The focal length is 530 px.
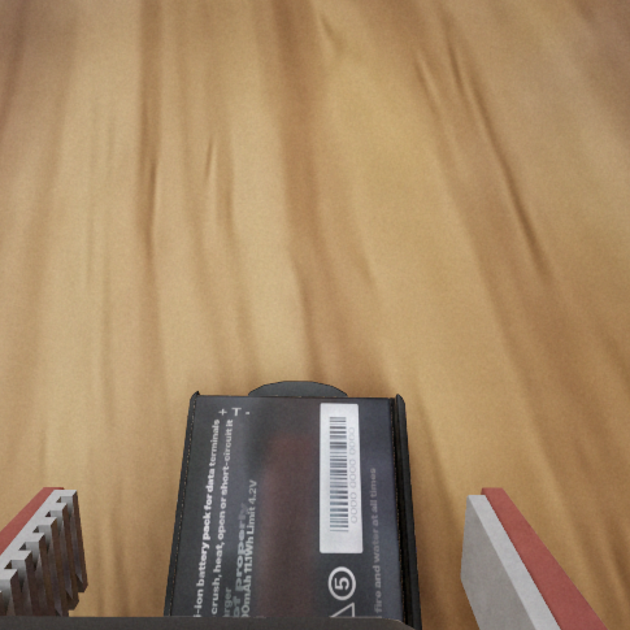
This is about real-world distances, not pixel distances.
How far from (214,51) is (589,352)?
19.1 cm

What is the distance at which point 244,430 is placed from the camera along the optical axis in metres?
0.13

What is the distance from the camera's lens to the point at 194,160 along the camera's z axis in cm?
20.0

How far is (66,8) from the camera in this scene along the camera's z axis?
24.3cm

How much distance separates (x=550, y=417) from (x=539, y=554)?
83 millimetres

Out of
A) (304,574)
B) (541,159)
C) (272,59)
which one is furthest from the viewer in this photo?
(272,59)

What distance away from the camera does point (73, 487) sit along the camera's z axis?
0.471 feet

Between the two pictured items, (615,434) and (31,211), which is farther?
(31,211)

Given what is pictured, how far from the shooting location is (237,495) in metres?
0.12

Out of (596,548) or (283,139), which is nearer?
(596,548)

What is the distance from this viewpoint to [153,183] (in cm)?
19.4

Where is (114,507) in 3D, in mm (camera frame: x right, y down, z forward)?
(-53, 51, 142)

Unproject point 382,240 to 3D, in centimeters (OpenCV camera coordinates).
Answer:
(2.3, -2.6, 18.4)

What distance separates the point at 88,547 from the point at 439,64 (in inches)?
8.69

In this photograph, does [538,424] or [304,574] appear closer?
[304,574]

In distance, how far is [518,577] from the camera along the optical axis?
0.08m

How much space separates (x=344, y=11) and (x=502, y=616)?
0.25 m

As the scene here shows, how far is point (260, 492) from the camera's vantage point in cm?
12.1

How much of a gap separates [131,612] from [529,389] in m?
0.12

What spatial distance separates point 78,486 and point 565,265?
16.6 centimetres

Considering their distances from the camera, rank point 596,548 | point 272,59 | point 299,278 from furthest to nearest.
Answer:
point 272,59
point 299,278
point 596,548

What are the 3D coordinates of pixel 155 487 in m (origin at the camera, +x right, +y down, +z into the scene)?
(-0.043, 0.047, 0.144)

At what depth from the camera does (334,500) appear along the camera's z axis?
0.395 feet
